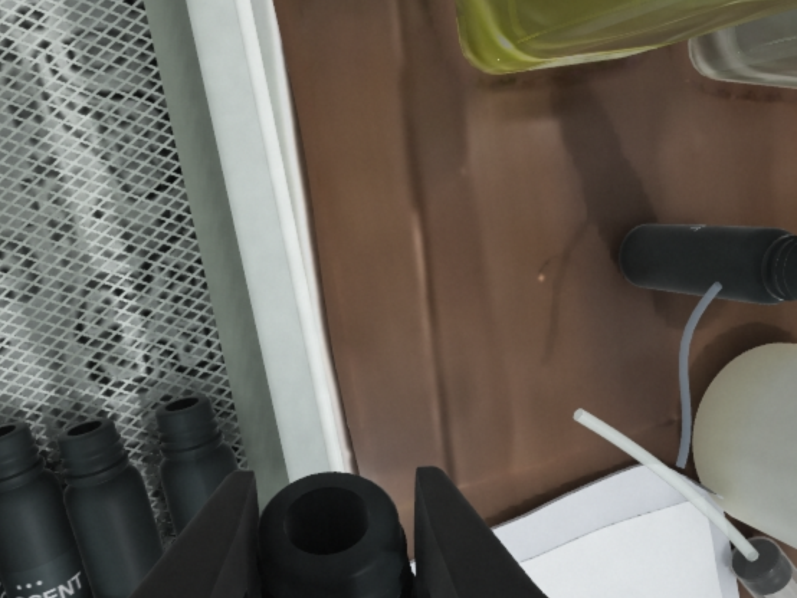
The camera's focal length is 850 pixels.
<question>If the hand keeps moving straight where it points, how far until the fingertips are level with the white mesh tray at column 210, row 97, in m?</question>
<answer>Approximately 0.153 metres.</answer>
<question>In which direction and by how much should the end effector translate sideways to align with the white mesh tray, in m?</question>
<answer>Approximately 0.035 metres to the left.</answer>
<question>left/right distance from the fingertips to the black bottle at column 770, row 263
Report lengths in m.</question>
<answer>Approximately 0.126 metres to the right.</answer>
<question>Compute the distance along the gripper's forward axis from the finger tips to the black bottle at column 770, row 263. Report lengths in m.</question>
<answer>Around 0.134 metres forward.</answer>
